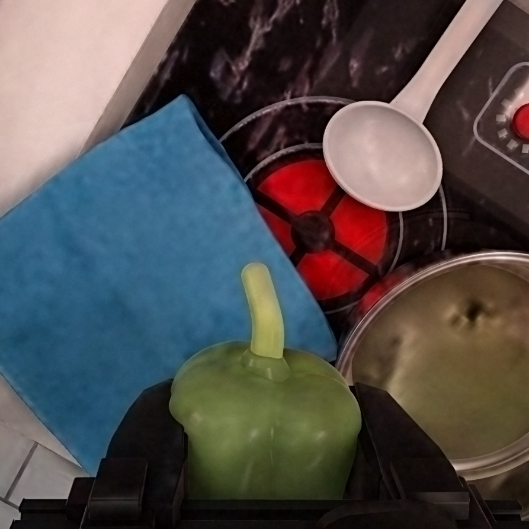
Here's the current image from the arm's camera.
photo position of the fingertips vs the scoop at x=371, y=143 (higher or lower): Lower.
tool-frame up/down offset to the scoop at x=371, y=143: Up by 61 millimeters.
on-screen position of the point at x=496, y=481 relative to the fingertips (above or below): Below.
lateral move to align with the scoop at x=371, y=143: Right by 39 millimeters.
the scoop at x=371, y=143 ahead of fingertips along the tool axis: 69 millimeters.
